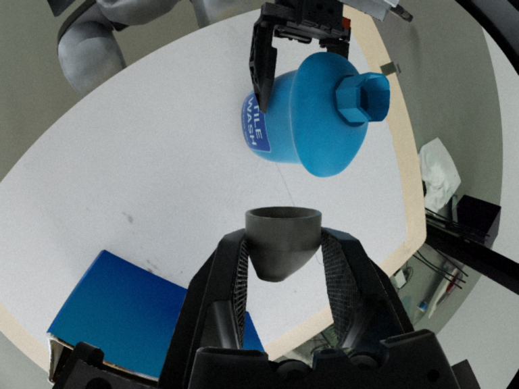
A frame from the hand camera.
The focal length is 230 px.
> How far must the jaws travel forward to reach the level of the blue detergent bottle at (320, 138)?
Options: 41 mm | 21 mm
41 mm
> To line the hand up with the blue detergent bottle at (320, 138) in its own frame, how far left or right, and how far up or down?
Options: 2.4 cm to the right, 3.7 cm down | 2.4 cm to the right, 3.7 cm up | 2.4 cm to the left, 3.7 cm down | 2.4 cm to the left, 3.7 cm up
2.4 cm to the right, 3.7 cm up
